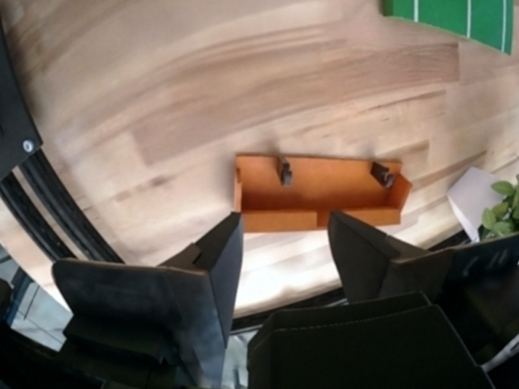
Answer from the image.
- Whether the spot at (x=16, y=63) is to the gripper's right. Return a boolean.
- false
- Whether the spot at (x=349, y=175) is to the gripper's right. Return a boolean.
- true
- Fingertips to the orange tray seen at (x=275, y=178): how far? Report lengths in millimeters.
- 88 millimeters
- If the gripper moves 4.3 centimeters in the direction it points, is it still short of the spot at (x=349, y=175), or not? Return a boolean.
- true
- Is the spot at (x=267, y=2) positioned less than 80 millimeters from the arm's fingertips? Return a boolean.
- false
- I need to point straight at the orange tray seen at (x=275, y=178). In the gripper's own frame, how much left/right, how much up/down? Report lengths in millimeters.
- left: 2 millimeters; down: 11 millimeters
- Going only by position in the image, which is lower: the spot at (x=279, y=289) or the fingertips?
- the spot at (x=279, y=289)
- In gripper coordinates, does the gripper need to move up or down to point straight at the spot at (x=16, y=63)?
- up
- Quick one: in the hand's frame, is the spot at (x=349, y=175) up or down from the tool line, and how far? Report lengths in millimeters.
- down: 11 millimeters
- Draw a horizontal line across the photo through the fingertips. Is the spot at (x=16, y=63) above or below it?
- above
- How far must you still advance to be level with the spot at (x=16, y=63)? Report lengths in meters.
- 0.040 meters
